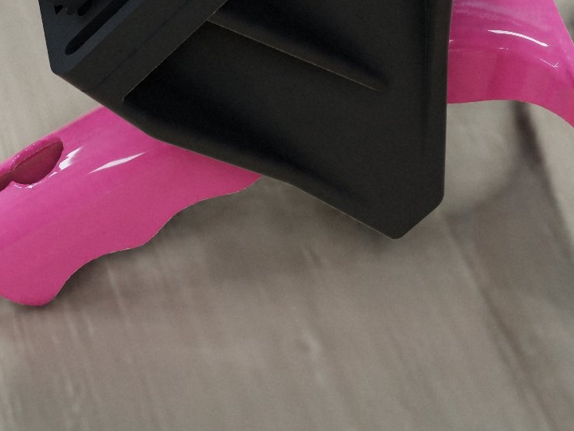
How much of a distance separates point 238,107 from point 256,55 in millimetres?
11

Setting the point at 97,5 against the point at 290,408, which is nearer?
the point at 97,5

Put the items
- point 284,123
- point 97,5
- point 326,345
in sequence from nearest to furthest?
point 97,5 → point 284,123 → point 326,345

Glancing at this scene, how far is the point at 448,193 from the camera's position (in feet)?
1.660

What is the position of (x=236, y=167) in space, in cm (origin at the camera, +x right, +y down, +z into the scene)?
(-0.9, -0.9, 47.9)

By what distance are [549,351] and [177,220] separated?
0.259ft

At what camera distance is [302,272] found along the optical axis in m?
0.493

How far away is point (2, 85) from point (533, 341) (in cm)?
13.2

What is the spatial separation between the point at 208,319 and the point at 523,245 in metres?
0.060

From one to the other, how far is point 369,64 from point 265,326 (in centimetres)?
6.3

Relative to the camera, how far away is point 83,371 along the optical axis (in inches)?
18.83

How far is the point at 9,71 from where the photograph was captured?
1.793ft

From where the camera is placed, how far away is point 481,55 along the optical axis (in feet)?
1.550

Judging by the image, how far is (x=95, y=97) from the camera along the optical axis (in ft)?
1.361

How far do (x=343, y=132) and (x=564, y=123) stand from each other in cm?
8.0

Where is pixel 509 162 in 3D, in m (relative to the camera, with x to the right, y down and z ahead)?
(0.042, -0.010, 0.511)

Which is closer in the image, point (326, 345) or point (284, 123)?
point (284, 123)

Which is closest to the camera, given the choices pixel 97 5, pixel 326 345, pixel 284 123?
pixel 97 5

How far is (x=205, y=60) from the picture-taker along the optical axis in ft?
1.426

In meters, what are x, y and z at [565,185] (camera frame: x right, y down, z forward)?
(0.052, -0.006, 0.505)

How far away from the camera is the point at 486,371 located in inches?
18.48

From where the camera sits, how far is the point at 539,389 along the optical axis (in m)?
0.465
